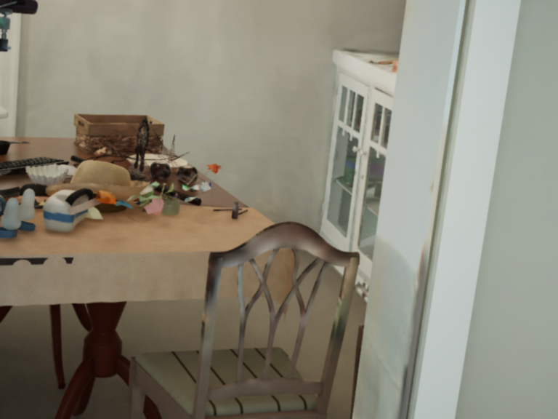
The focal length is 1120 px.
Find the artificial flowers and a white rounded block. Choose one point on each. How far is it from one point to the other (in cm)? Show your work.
Artificial flowers: at (164, 203), depth ≈ 346.6 cm
White rounded block: at (58, 217), depth ≈ 315.7 cm
Offset across the image ≈ 27.0 cm
Depth offset = 346.6 - 315.7 = 30.9 cm
Straight-line distance = sqrt(offset across the image^2 + depth offset^2) = sqrt(27.0^2 + 30.9^2) = 41.0 cm
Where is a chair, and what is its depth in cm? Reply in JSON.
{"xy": [183, 384], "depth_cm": 305.0}
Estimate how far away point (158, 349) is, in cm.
447.3
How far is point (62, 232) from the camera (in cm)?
317.8
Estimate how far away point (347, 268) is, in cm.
287.5
